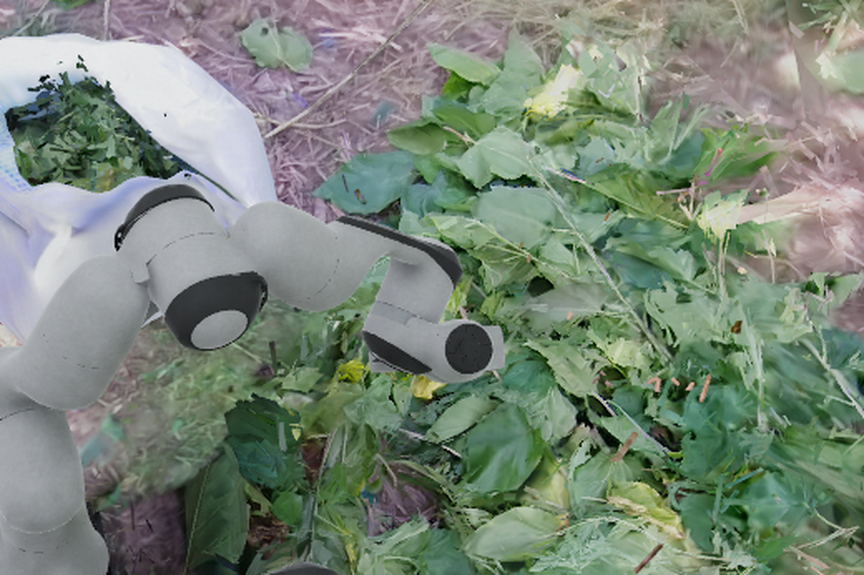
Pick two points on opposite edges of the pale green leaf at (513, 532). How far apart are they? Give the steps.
Real span ≈ 13.2 cm
Edges: (470, 537), (563, 527)
Span in pixels = √((563 − 470)² + (537 − 527)²) = 94 px
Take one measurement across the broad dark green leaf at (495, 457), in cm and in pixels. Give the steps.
Real span ≈ 12.7 cm
Edges: (470, 483), (531, 422)
Span in pixels = √((531 − 470)² + (483 − 422)²) = 86 px
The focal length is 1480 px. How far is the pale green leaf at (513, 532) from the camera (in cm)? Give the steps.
Depth = focal length × real span / span in pixels = 1480 × 13.2 / 94 = 207.8 cm
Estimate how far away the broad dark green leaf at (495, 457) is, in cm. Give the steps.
Depth = focal length × real span / span in pixels = 1480 × 12.7 / 86 = 218.6 cm
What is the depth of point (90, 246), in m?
2.08
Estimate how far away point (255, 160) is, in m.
2.22
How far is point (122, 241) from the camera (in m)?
1.75
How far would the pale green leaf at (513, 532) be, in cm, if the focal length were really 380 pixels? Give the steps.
Depth = focal length × real span / span in pixels = 380 × 13.2 / 94 = 53.4 cm
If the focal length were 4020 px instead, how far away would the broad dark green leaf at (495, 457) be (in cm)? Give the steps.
Depth = focal length × real span / span in pixels = 4020 × 12.7 / 86 = 593.7 cm
